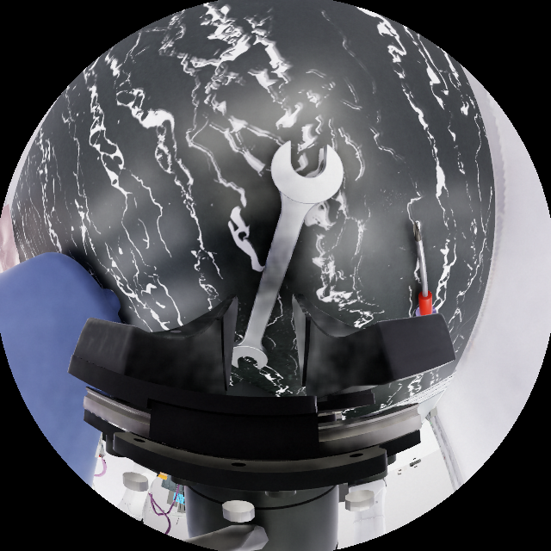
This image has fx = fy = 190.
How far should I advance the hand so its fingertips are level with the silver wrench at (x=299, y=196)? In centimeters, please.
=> 3.5 cm
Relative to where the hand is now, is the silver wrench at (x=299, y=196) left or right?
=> right
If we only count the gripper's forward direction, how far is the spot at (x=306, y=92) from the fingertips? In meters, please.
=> 0.077 m
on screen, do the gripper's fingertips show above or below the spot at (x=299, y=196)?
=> below
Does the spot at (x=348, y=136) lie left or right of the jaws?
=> right
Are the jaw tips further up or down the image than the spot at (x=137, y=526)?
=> up
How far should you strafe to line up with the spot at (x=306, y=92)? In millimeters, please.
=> 29 mm right
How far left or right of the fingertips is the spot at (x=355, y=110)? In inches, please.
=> 2.6 in right
